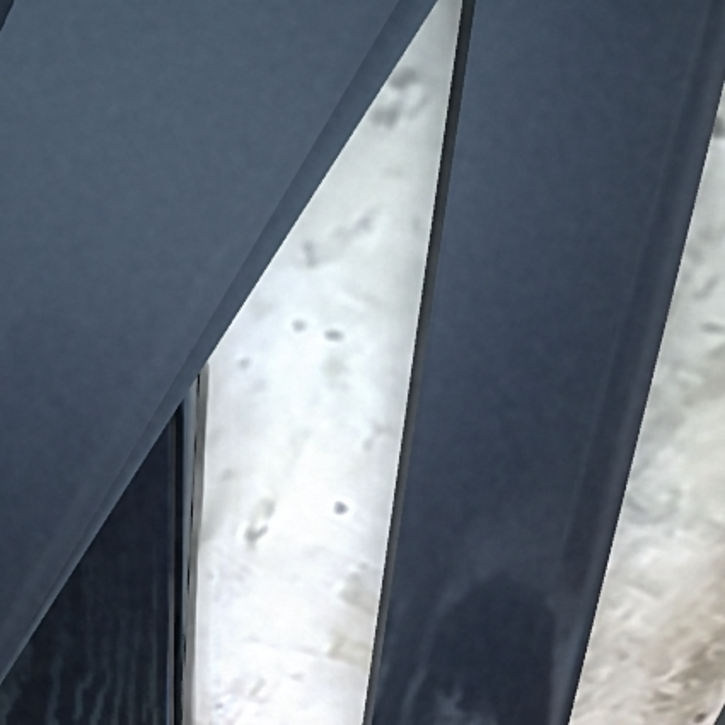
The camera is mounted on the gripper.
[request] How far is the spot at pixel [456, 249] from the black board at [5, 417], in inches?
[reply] 3.7 in
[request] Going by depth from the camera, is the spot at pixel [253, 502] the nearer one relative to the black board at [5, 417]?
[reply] nope
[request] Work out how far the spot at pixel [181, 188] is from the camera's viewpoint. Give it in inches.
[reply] 8.0 in
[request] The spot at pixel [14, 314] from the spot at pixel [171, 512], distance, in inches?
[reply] 3.0 in
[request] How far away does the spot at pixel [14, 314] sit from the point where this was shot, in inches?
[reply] 8.3 in
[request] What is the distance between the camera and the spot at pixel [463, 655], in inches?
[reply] 12.3 in
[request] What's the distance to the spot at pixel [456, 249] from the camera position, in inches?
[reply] 10.3 in
